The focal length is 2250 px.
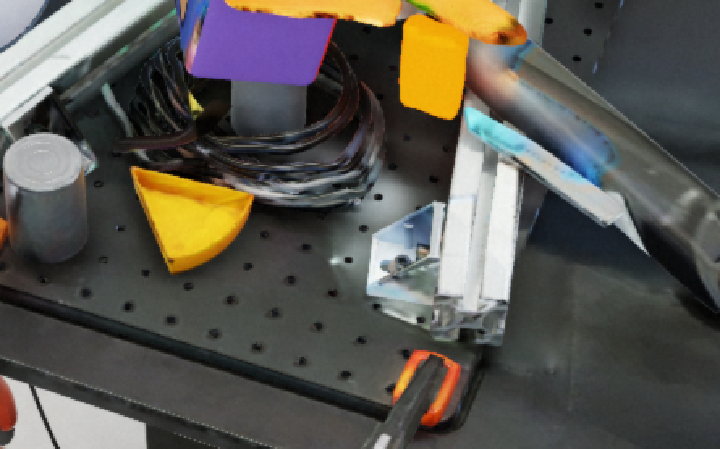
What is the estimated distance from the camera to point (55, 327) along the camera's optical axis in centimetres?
122.9

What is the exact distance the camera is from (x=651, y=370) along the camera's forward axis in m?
1.229

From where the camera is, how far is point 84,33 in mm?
1307

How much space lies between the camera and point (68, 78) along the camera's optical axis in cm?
129.2

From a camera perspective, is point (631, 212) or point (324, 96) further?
point (324, 96)

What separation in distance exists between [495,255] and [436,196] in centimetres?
9.2

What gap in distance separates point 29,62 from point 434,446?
333 mm

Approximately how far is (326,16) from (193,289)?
0.563 feet

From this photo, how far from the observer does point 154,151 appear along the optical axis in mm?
1290

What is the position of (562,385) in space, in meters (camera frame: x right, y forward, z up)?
(0.110, 1.219, -0.087)

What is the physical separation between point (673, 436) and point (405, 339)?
153 mm

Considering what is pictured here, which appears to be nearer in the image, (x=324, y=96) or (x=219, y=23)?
(x=219, y=23)

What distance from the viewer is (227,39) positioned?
3.981ft

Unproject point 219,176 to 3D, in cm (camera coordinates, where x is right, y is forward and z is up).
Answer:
(-8.0, 127.6, 2.7)

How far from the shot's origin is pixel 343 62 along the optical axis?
130.0 centimetres

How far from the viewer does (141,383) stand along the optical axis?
120.7cm

